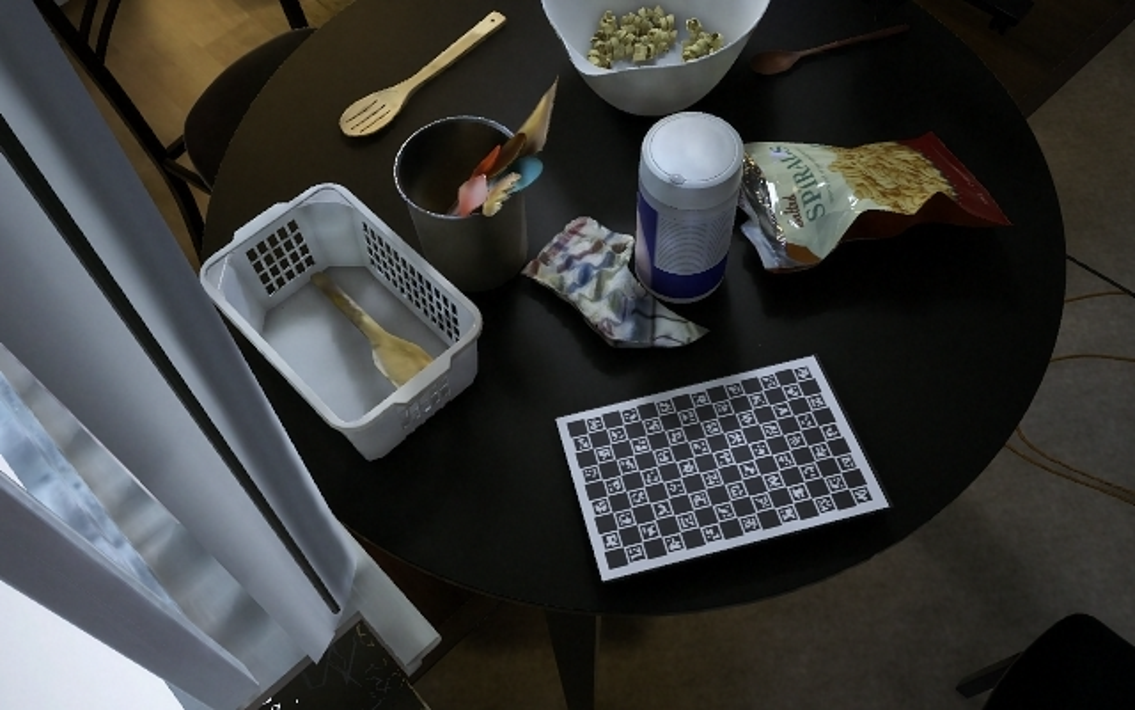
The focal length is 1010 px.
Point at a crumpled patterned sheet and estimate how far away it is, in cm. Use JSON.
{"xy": [589, 274], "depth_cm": 119.6}
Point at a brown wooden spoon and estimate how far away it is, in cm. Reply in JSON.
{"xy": [781, 59], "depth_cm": 137.7}
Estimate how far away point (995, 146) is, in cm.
129.4
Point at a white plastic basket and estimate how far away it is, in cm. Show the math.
Location: (330, 341)
Edge pixels: (255, 218), (443, 406)
Apparent span = sqrt((443 - 255)^2 + (406 - 218)^2) = 266 px
Actual span ≈ 29.5 cm
Depth = focal length * actual span / apparent span = 1010 * 29.5 / 266 = 112.0 cm
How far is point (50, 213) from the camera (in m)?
0.366
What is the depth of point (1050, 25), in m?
2.476
